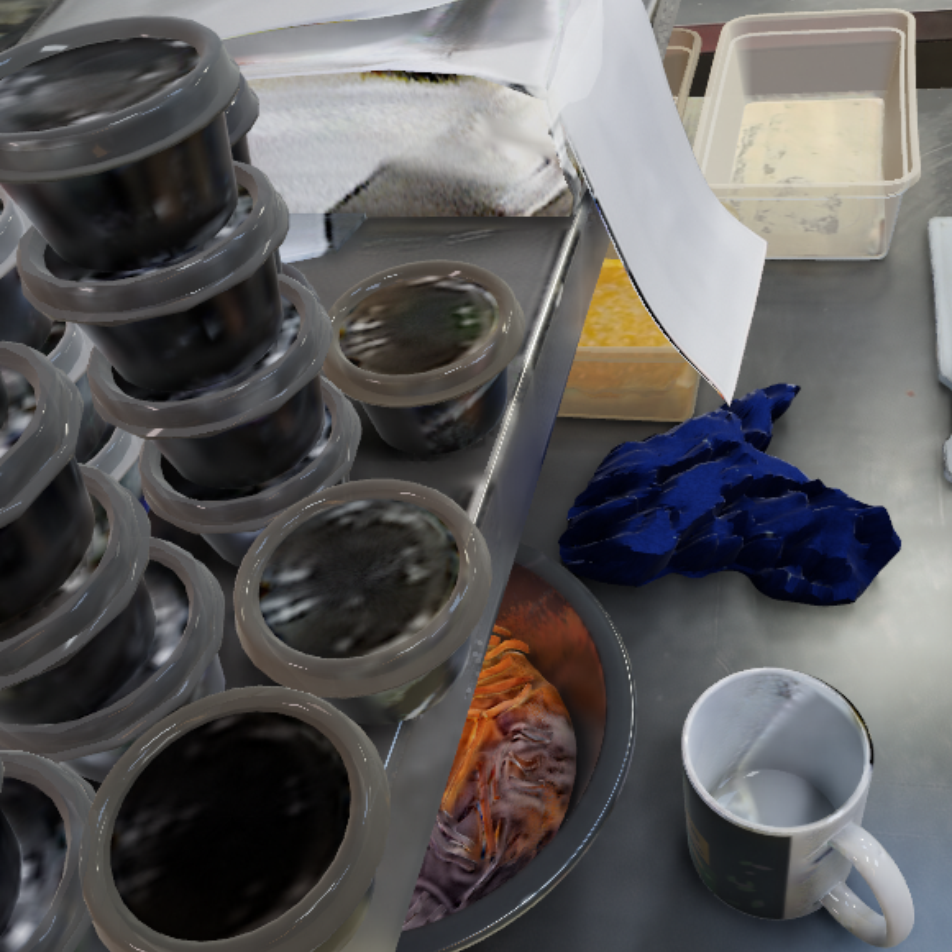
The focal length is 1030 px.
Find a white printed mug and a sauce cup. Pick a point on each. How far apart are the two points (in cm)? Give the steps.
White printed mug: pixel (813, 768), depth: about 52.5 cm
Sauce cup: pixel (325, 590), depth: about 17.8 cm
Offset across the image: about 21.6 cm
Depth offset = 52.5 - 17.8 = 34.7 cm
Straight-line distance = sqrt(offset across the image^2 + depth offset^2) = sqrt(21.6^2 + 34.7^2) = 40.9 cm
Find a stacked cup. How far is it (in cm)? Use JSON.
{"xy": [138, 168], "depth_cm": 15.1}
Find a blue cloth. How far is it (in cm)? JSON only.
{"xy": [665, 511], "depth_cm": 63.3}
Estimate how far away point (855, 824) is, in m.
0.440
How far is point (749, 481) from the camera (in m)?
0.647
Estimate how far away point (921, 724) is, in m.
0.557
